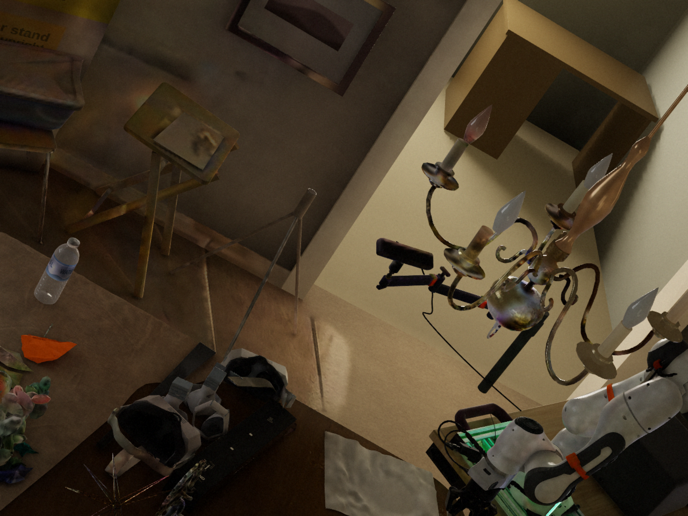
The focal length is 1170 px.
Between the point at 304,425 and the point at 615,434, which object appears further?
the point at 304,425

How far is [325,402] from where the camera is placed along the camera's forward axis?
15.108ft

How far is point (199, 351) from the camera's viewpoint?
3099mm

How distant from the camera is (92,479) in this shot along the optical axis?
258.2 cm

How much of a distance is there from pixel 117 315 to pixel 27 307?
24.9 cm

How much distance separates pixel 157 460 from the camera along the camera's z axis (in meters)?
2.591

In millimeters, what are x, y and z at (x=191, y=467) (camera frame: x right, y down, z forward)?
(-348, 476, 2668)

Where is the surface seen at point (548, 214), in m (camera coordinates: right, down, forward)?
(0.419, -0.090, 2.404)

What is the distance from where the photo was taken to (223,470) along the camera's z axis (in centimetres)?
271.4

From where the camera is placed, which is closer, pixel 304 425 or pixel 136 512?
pixel 136 512

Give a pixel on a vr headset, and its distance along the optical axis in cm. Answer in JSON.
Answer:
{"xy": [166, 432], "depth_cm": 274.8}

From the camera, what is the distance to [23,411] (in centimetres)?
252.2

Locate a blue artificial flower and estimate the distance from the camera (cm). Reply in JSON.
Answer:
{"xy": [15, 474], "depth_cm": 245.7}

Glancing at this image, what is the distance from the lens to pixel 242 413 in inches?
118.98

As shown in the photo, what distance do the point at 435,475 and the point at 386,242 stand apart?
1823 millimetres

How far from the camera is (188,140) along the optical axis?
4222 mm

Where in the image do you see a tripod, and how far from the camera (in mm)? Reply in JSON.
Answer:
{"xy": [309, 193], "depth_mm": 4298}

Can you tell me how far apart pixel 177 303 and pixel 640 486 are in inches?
77.96

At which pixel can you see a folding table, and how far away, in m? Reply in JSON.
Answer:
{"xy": [156, 115], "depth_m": 4.253}

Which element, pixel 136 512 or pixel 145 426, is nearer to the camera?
pixel 136 512

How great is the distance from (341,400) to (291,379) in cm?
22.7
